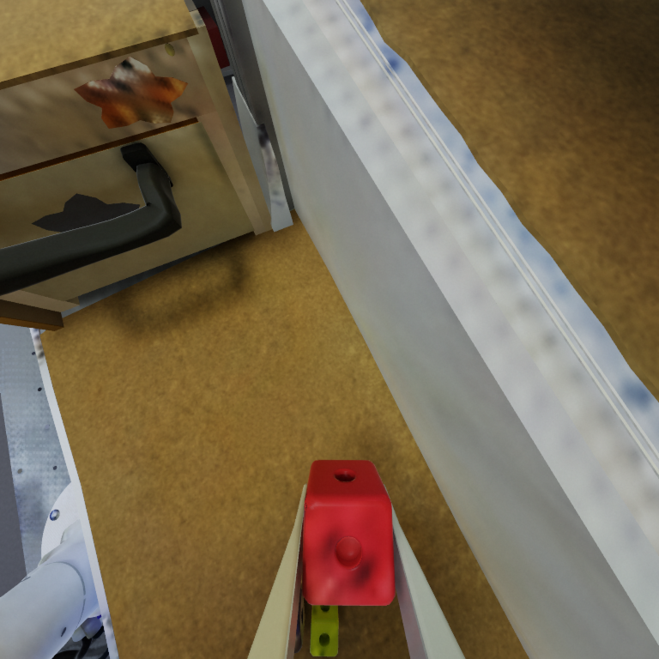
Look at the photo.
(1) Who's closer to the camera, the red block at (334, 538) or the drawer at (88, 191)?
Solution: The red block.
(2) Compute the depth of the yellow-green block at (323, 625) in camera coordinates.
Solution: 234 mm.
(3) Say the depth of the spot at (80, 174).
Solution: 199 mm.
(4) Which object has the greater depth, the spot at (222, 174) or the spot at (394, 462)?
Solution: The spot at (394, 462).
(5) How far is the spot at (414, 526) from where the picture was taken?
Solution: 283 mm.
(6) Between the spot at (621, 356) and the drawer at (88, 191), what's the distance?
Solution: 446 mm.
